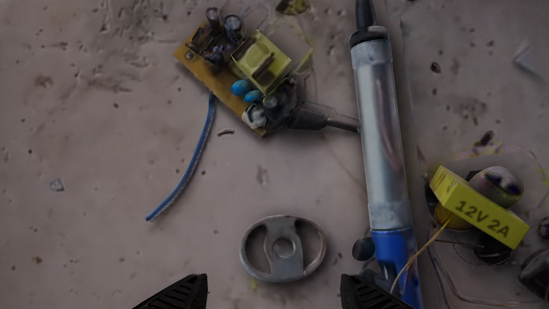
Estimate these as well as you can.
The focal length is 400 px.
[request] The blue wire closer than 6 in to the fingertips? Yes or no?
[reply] Yes.
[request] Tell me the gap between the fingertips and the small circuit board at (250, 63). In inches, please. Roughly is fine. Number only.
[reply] 4
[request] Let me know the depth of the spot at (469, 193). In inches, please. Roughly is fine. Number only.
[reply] 6
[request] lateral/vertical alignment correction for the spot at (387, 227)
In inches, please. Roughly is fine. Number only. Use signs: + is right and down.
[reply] [2, 0]
